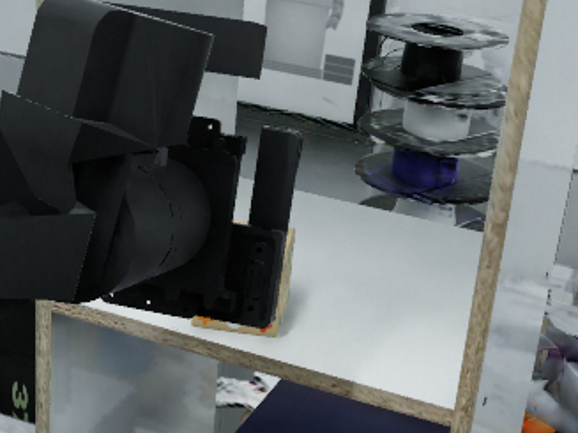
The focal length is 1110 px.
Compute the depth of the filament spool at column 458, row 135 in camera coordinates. Approximately 1.52 meters.
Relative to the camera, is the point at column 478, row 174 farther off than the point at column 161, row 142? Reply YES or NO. YES.
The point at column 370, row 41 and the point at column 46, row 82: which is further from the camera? The point at column 370, row 41.
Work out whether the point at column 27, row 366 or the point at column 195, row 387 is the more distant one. The point at column 27, row 366.
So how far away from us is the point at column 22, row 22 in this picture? Approximately 2.03 meters.
